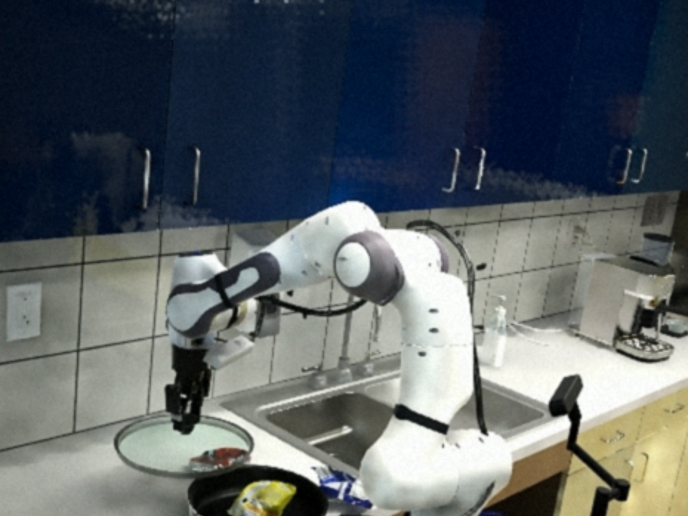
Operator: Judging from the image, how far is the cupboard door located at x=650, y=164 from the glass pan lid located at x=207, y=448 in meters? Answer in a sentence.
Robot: It comes to 1.92 m.
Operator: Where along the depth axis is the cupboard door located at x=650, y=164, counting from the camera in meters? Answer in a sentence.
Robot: It's 3.07 m away.
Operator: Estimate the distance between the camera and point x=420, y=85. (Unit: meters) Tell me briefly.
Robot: About 2.12 m from the camera.
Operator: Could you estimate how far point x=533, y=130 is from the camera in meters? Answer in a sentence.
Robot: The depth is 2.51 m.
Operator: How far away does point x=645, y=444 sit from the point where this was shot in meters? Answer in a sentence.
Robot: It's 3.08 m away.
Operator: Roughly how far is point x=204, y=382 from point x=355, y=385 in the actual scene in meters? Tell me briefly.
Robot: Close to 0.84 m.
